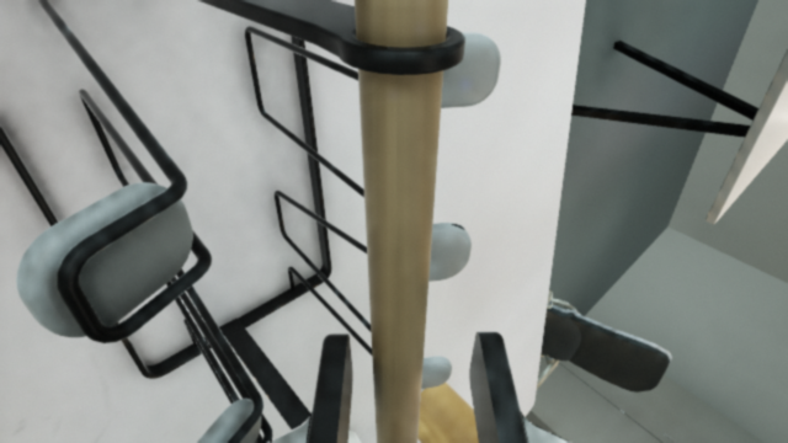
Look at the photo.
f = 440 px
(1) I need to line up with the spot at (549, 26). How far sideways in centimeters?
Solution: right: 13
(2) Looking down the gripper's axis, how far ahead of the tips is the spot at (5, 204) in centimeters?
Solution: 8
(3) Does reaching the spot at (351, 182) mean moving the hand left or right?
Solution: left
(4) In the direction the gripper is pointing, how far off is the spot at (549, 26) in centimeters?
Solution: 34
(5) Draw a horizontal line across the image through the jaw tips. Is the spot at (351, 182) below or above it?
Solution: above
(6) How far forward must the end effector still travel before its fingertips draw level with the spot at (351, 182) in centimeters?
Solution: 9
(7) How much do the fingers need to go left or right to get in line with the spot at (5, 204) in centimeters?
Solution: left: 18
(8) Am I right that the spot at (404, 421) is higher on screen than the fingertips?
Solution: no
